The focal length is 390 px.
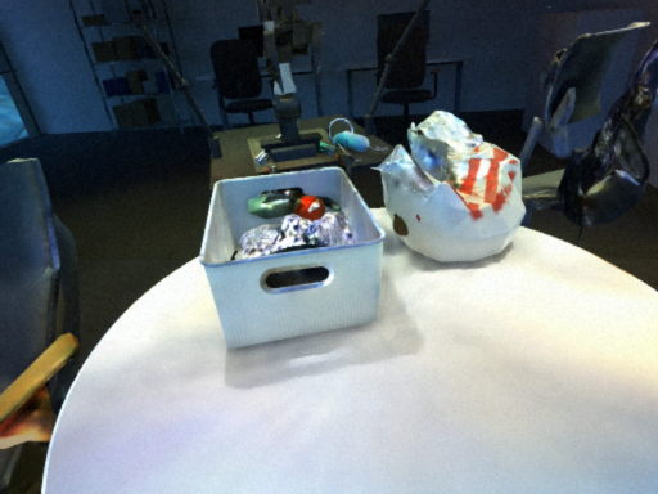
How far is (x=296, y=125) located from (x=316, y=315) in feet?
2.544

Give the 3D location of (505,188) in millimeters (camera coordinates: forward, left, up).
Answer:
(832, -373, 123)

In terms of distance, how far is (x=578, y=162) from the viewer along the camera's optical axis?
112.2 cm

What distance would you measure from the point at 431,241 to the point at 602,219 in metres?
0.610

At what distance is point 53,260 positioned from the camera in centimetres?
104.3

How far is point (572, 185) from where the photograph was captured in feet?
3.776

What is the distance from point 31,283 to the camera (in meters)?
1.026

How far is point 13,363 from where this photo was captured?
3.401 ft

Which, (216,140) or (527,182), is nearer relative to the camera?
(216,140)

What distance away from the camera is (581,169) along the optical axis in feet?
3.647

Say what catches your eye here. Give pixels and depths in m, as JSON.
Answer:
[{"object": "pale blue rounded cylinder", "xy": [355, 142], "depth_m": 1.289}, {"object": "white storage bin", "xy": [275, 309], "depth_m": 0.644}, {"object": "white bag", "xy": [467, 188], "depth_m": 0.830}, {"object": "office chair", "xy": [585, 200], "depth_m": 1.124}]

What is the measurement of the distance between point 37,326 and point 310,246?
0.775 metres

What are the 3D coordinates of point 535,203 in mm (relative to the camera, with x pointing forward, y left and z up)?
(1220, -638, 133)

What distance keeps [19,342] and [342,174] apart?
3.083 ft

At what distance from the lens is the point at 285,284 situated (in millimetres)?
781

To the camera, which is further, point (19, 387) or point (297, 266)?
point (19, 387)

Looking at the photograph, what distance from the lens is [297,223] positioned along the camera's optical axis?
86.5cm

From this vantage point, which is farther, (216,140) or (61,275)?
(216,140)
